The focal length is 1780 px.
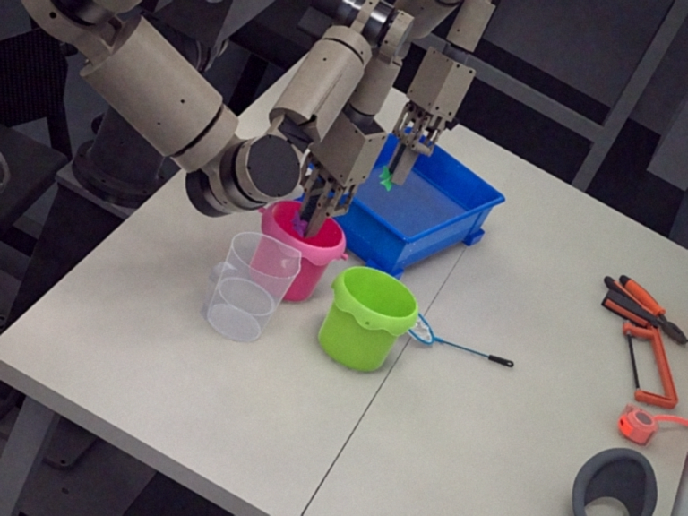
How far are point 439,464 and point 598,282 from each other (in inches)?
26.74

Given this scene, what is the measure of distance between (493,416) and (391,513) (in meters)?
0.312

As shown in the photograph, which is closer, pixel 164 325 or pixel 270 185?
pixel 270 185

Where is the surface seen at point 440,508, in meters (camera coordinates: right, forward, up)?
(0.115, 2.134, -0.300)

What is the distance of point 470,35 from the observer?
252.4 cm

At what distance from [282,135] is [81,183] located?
0.532 meters

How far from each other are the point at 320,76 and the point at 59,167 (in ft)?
3.110

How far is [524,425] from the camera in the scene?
2362mm

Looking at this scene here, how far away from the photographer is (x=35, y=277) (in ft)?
8.499

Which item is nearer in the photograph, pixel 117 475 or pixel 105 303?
pixel 105 303

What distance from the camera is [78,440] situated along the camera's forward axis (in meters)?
2.689

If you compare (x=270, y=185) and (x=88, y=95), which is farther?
(x=88, y=95)

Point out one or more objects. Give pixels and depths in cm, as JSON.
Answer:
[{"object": "green bucket", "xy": [360, 302], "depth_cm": 235.5}, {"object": "orange hacksaw", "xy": [612, 299], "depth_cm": 271.3}, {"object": "tape measure", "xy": [633, 426], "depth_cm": 242.2}]

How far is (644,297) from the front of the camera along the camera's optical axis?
109.48 inches

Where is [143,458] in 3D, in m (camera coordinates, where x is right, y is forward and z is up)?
(-0.226, 2.014, -0.226)

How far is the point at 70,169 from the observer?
2.527 m

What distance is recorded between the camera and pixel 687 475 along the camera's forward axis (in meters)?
2.452

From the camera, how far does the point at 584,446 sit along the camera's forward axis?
2379 millimetres
